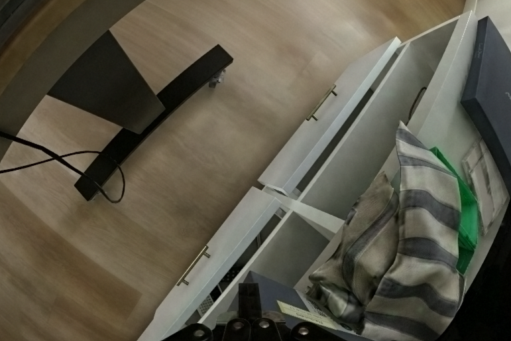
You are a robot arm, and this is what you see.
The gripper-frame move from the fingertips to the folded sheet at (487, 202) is 42 cm right, 3 cm up and 15 cm forward.
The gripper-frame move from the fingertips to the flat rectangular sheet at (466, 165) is 34 cm right, 8 cm up and 15 cm forward.
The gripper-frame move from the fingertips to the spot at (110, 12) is 14 cm left, 24 cm up and 8 cm forward.
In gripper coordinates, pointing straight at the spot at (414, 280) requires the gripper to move down.
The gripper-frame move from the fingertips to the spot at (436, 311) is 20 cm right, 6 cm down and 3 cm forward.
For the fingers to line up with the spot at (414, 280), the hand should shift 15 cm right.
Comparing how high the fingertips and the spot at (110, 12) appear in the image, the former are lower.
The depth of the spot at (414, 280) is 19 cm.
